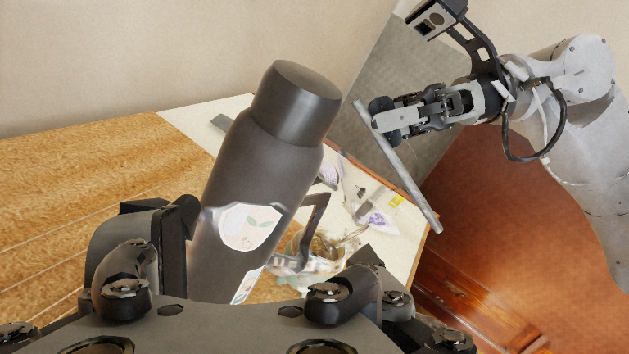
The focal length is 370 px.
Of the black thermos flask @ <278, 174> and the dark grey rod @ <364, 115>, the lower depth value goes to the black thermos flask.
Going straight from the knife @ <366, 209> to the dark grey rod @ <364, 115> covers 16.8 in.
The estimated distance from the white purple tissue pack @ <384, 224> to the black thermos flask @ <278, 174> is 19.6 in.
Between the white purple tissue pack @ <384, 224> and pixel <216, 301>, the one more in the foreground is pixel <216, 301>.
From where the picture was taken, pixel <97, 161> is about 21.9 in away.
